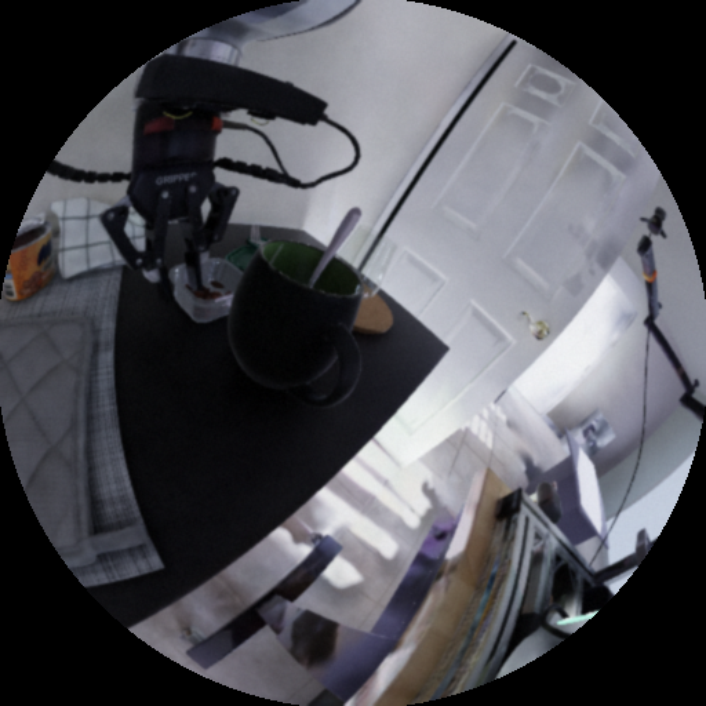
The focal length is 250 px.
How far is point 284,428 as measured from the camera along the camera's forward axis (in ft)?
0.62

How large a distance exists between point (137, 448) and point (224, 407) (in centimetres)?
7.9

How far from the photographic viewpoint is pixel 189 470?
4.93 inches

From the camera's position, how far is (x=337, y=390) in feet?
0.52

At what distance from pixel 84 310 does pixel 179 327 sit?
0.388ft

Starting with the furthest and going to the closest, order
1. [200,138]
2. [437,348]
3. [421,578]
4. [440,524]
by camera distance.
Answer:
[437,348] → [440,524] → [421,578] → [200,138]

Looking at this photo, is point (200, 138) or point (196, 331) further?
point (196, 331)

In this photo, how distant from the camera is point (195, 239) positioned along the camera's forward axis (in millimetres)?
173

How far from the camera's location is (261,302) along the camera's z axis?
5.81 inches

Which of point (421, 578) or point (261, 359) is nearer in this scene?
point (261, 359)

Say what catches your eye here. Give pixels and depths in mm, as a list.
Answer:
- spoon (350, 224): 202 mm
- gray woven placemat (104, 446): 94 mm
- dark mug (305, 339): 160 mm

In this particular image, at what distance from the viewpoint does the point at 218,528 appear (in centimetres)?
10.9

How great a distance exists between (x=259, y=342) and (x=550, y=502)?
39.3 centimetres

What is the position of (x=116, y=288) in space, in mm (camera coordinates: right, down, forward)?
(-264, -72, 177)

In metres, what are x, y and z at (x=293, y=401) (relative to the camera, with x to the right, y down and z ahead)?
(-0.054, 0.044, 0.214)

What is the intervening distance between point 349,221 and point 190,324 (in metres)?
0.18

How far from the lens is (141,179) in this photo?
0.10 m

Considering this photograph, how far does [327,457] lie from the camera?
0.19m
